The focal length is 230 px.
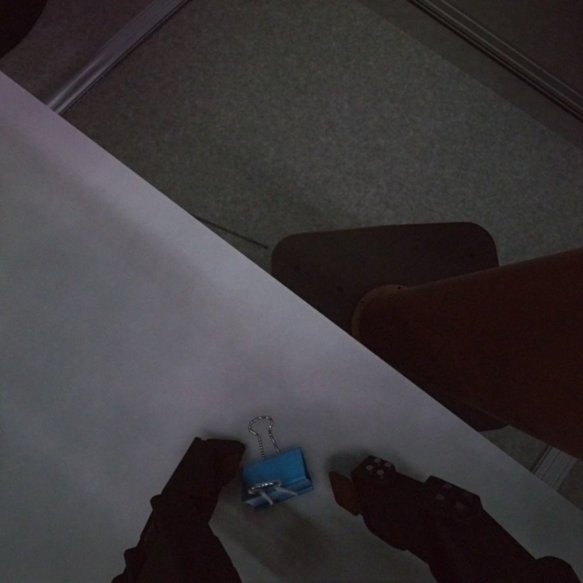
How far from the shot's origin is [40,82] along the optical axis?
0.89m

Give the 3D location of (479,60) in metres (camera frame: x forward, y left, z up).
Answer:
(0.917, -0.733, 0.904)

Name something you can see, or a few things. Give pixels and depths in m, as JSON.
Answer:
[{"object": "blue binder clip", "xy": [281, 475], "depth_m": 0.146}]

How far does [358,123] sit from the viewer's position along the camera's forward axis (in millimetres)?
884

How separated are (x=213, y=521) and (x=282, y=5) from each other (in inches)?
59.20

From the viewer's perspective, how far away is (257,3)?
3.058 feet

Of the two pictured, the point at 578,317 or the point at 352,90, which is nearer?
the point at 578,317

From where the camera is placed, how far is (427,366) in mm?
271

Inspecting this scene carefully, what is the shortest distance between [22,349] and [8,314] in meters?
0.03

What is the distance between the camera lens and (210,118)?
2.887 ft

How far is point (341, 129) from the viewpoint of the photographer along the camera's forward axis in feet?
2.89

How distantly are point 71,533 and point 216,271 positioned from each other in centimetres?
20.0

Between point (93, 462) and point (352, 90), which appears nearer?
point (93, 462)

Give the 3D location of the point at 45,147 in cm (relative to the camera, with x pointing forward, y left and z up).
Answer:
(18.5, 19.4, 11.4)

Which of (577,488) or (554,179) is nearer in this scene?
(577,488)

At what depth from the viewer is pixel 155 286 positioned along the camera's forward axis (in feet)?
0.57

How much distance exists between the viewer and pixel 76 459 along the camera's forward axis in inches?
6.38

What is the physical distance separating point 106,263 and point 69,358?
7.2 cm
